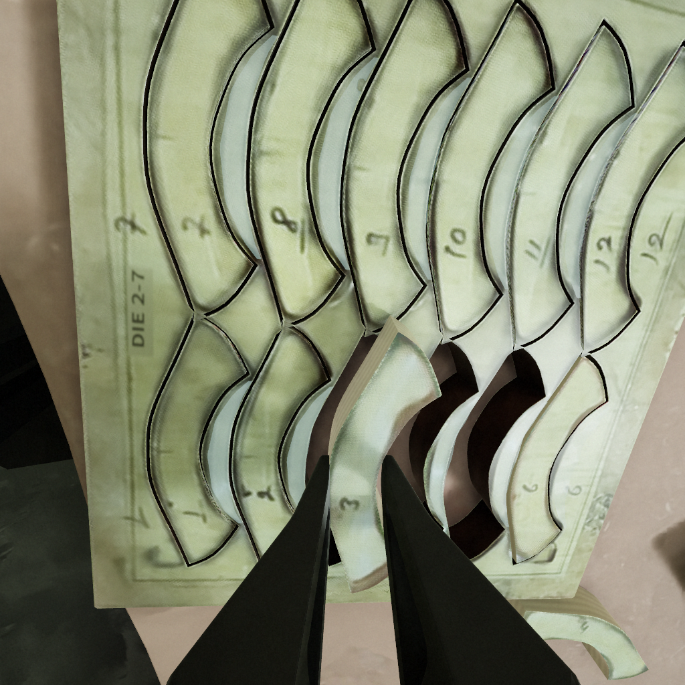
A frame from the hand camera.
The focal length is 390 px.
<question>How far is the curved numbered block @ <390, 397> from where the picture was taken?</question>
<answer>114 mm.</answer>
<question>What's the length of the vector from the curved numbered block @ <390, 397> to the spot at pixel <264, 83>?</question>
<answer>94 mm.</answer>
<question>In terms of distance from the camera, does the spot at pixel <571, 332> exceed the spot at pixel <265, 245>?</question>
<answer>Yes.</answer>
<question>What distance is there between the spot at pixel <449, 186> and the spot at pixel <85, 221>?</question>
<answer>107 mm.</answer>
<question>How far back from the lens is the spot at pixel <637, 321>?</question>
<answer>142 mm.</answer>
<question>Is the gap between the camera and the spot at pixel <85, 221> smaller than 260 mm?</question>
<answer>Yes.</answer>
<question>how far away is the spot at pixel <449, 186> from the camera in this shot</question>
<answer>119 mm.</answer>
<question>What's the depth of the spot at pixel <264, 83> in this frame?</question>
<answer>105 mm.</answer>
